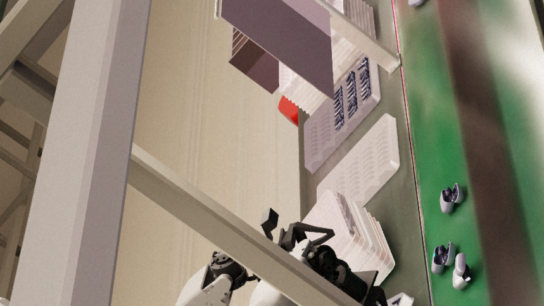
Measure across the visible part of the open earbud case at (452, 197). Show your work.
Physical span ≈ 5.1 cm
Edges: (440, 204), (462, 192)
Span in the image = sqrt((462 - 440)^2 + (204 - 192)^2) = 25 px
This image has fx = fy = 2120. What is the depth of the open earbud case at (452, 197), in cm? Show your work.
Depth = focal length * physical span / span in the image = 2120 * 5.1 / 25 = 432.5 cm
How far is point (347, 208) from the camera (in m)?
4.443
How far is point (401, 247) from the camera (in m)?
4.355
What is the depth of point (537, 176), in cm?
401.0
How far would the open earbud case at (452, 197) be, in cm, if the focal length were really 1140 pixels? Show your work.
Depth = focal length * physical span / span in the image = 1140 * 5.1 / 25 = 232.6 cm
